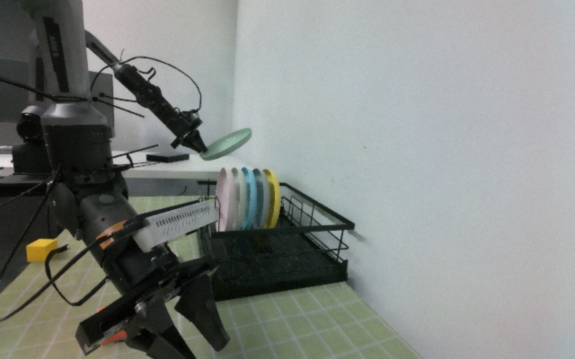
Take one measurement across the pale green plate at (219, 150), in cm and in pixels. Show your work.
Physical size ≈ 18.5 cm
Edges: (201, 158), (251, 131)
Size in pixels = √((251 - 201)² + (158 - 131)²) = 57 px
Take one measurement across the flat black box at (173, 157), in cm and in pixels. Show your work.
Physical size ≈ 21.8 cm
Edges: (146, 157), (189, 157)
Size in pixels = 189 - 146 = 43 px
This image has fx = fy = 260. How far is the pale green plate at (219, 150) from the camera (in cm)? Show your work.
Distance = focal length × physical size / size in pixels = 260 × 18.5 / 57 = 84.4 cm
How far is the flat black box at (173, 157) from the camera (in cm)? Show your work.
Distance = focal length × physical size / size in pixels = 260 × 21.8 / 43 = 131.8 cm
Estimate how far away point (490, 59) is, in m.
0.35
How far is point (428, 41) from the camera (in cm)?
43.8
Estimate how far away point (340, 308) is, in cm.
47.8
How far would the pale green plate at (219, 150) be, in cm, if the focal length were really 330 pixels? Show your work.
Distance = focal length × physical size / size in pixels = 330 × 18.5 / 57 = 107.1 cm
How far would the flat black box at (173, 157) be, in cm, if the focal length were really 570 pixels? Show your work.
Distance = focal length × physical size / size in pixels = 570 × 21.8 / 43 = 289.0 cm
